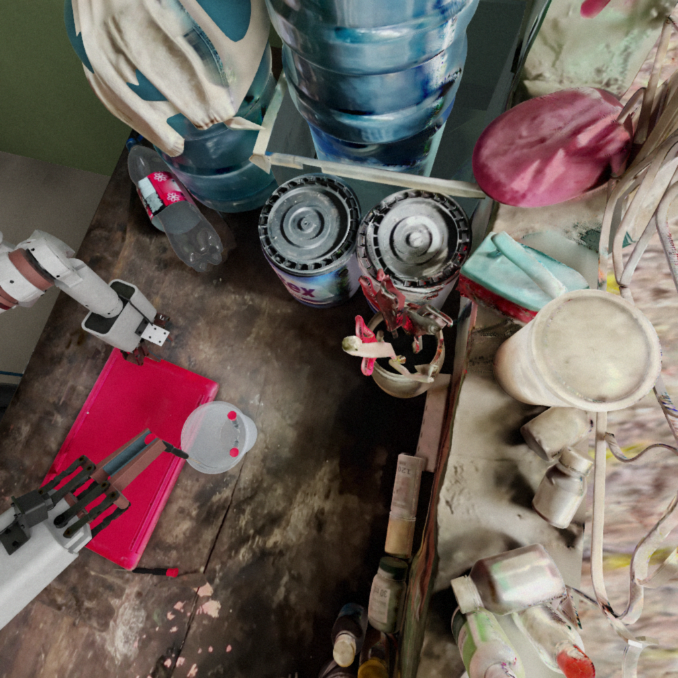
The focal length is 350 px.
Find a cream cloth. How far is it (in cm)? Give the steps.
Pixel: (198, 68)
Edge pixels: (86, 78), (253, 78)
Span in the image = 253 − 86 = 167 px
Real span ≈ 22.8 cm
Depth = focal length × real span / span in the image = 350 × 22.8 / 167 = 47.8 cm
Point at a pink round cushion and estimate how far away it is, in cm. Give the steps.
Pixel: (532, 143)
Edge pixels: (472, 170), (632, 126)
Span in the image = √((632 − 472)² + (170 − 126)²) = 166 px
Real span ≈ 22.2 cm
Depth = focal length × real span / span in the image = 350 × 22.2 / 166 = 46.8 cm
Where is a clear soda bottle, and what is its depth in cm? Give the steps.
Pixel: (172, 212)
Edge pixels: (130, 151), (209, 262)
Span in the image = √((209 − 130)² + (262 − 151)²) = 136 px
Real span ≈ 28.7 cm
Depth = focal length × real span / span in the image = 350 × 28.7 / 136 = 73.9 cm
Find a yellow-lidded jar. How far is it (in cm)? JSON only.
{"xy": [369, 649], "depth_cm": 52.5}
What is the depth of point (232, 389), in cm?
70.5
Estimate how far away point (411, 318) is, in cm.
42.4
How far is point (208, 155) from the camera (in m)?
0.599
